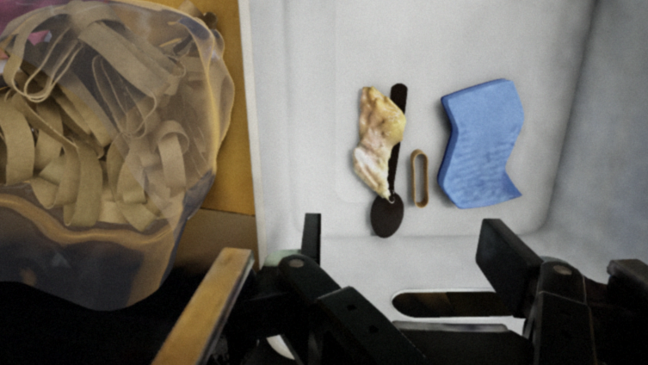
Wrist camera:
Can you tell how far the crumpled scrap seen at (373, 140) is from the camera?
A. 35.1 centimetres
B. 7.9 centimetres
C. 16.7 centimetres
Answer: A
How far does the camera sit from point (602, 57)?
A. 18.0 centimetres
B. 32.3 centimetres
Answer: B
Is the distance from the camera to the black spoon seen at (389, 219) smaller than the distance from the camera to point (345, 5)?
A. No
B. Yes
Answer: A
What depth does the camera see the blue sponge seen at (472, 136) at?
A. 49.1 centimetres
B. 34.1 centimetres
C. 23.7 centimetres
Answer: B
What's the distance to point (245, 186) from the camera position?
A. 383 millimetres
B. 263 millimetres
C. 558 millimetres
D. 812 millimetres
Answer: A
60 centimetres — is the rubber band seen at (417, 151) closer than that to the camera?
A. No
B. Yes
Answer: B
